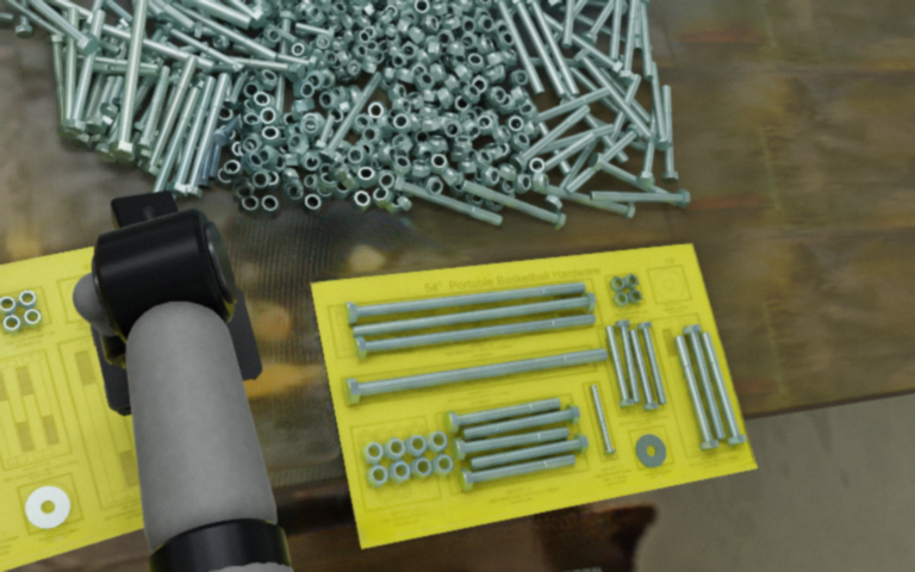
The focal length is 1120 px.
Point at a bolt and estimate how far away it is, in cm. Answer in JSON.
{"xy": [723, 400], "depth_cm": 102.2}
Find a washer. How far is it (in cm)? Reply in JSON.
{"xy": [654, 441], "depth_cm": 99.2}
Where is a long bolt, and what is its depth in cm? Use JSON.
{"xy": [520, 367], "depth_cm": 95.9}
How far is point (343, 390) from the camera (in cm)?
91.0
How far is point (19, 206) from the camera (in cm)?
87.2
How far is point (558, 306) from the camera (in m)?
0.992
